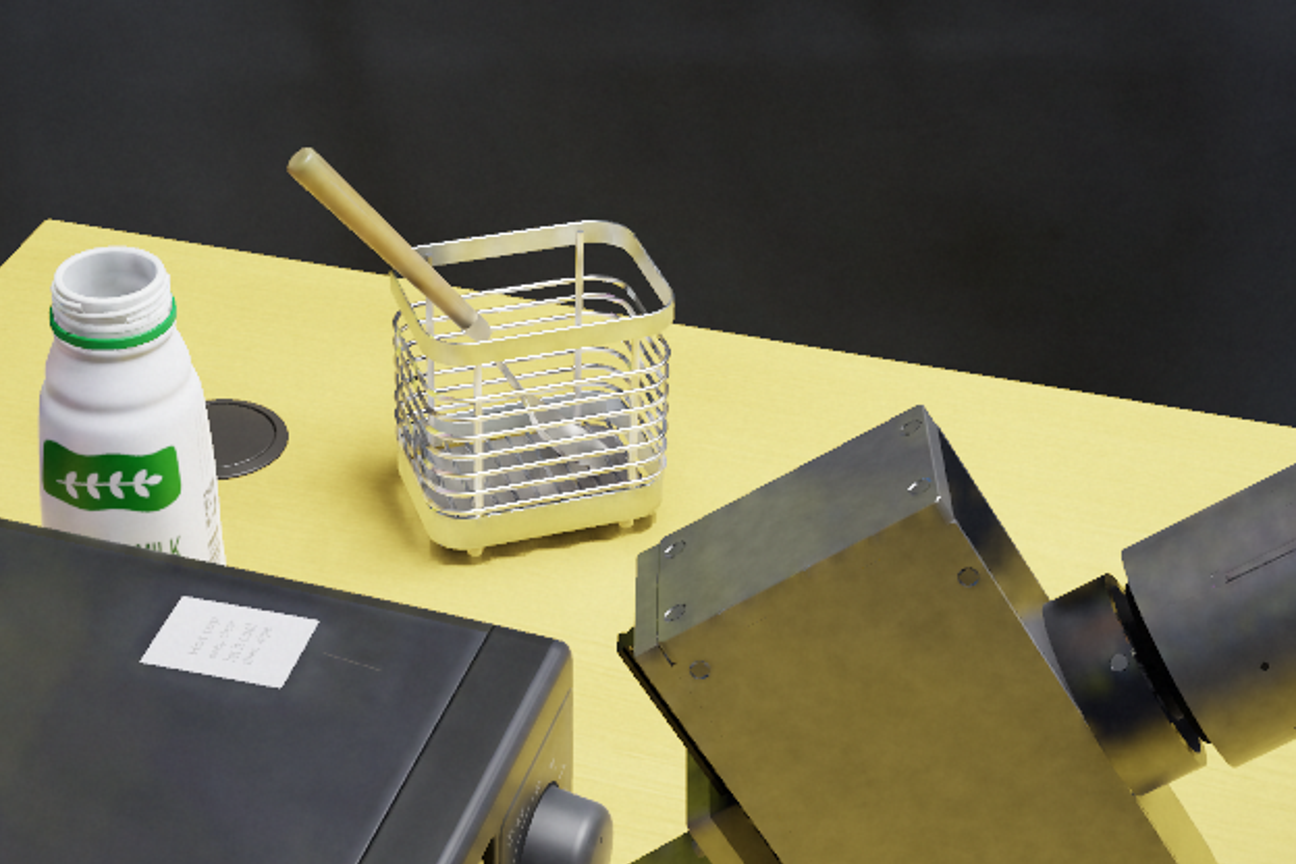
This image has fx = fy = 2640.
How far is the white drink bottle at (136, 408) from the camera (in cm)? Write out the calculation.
Actual span ≈ 5.3 cm
Edge pixels: (37, 419), (205, 401)
Span in the image = sqrt((205 - 37)^2 + (419 - 401)^2) = 169 px
Depth = focal length * actual span / span in the image = 2640 * 5.3 / 169 = 82.8 cm
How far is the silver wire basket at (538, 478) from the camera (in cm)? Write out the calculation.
Actual span ≈ 10.9 cm
Edge pixels: (395, 393), (668, 383)
Span in the image = sqrt((668 - 395)^2 + (393 - 383)^2) = 273 px
Depth = focal length * actual span / span in the image = 2640 * 10.9 / 273 = 105.4 cm
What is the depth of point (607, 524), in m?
1.054
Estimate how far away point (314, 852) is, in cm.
61.1
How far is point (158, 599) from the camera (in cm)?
69.2
